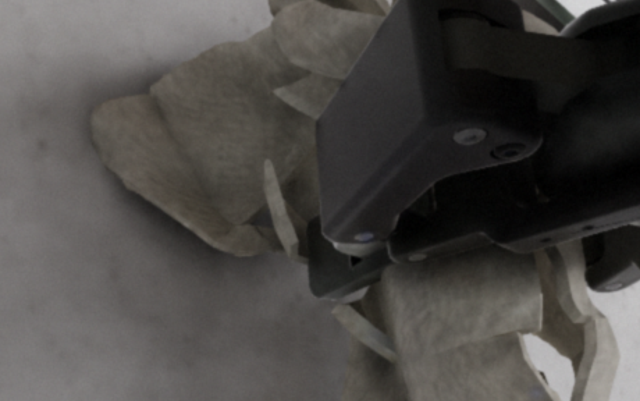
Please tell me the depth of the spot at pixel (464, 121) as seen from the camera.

14.5 centimetres.

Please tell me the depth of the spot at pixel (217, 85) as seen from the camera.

27.5 centimetres.

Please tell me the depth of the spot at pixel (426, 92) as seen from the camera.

14.7 centimetres.

